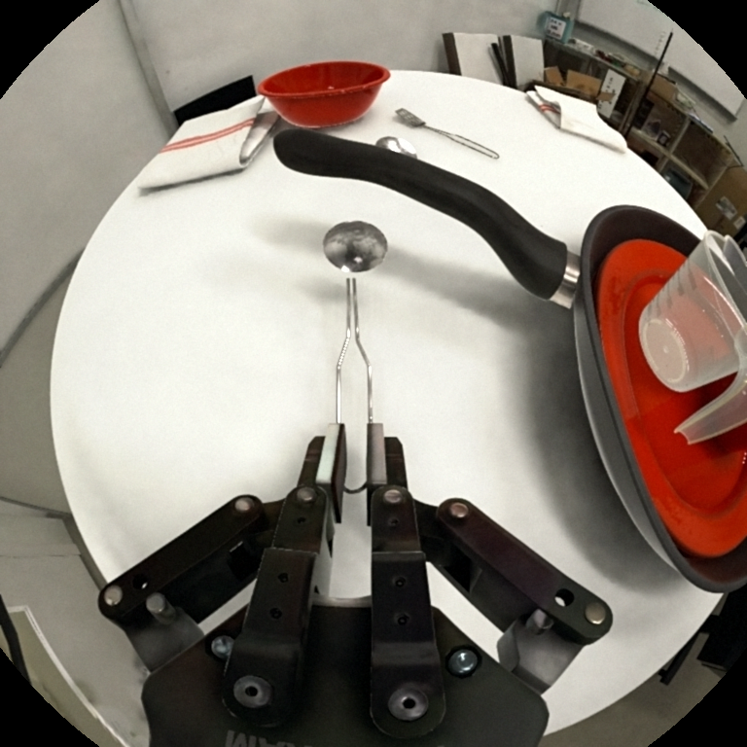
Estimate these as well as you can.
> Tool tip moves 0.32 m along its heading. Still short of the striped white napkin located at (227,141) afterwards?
no
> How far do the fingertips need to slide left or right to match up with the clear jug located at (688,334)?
0.183 m to the right
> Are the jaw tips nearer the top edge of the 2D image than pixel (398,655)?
yes
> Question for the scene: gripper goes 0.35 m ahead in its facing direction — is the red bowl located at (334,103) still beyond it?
no
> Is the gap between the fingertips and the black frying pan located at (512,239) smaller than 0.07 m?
no
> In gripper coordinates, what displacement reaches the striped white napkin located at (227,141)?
0.162 m to the left, 0.208 m up, 0.255 m forward
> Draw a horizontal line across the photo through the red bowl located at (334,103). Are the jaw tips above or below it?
below
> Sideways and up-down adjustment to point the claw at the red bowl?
0.036 m to the left, 0.238 m up
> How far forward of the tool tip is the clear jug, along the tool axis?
0.007 m
